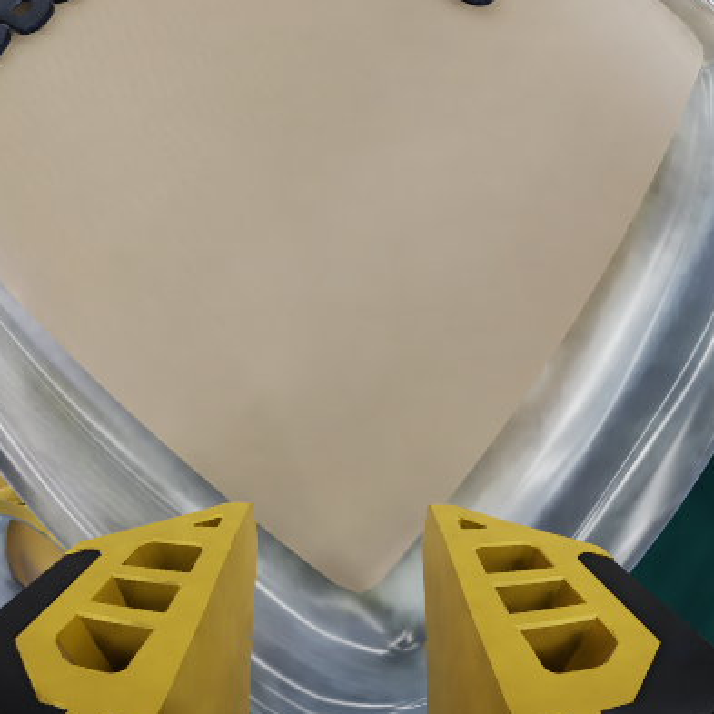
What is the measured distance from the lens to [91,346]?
144 mm

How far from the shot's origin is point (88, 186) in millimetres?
145

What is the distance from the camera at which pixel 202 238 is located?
0.148m

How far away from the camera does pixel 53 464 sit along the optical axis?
0.129 meters

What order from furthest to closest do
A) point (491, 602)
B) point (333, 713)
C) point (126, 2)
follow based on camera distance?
point (126, 2)
point (333, 713)
point (491, 602)

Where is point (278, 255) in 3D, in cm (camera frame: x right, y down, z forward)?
(-2.4, -3.2, 15.1)

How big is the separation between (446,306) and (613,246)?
0.234 ft

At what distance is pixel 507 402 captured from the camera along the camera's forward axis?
157 mm

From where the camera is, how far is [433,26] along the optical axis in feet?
0.521

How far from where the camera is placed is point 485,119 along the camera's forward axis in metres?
0.159

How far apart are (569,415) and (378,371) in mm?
75

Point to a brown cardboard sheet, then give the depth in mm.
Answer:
(188, 142), 149 mm

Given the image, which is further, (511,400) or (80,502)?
(511,400)

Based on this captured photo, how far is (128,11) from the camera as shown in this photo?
14.7 cm

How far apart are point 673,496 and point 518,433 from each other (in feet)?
0.206

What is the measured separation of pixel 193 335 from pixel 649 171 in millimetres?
184

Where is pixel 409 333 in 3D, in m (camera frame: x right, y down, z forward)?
(0.017, -0.007, 0.154)

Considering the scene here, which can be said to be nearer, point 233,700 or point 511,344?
point 233,700
